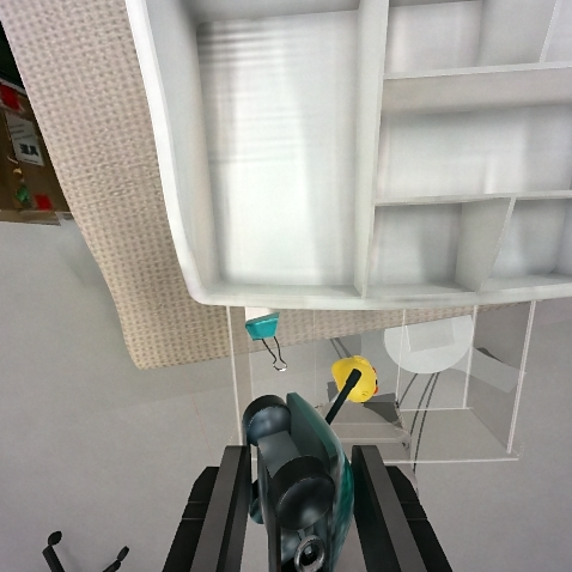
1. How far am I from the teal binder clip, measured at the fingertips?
My estimate: 14.5cm.
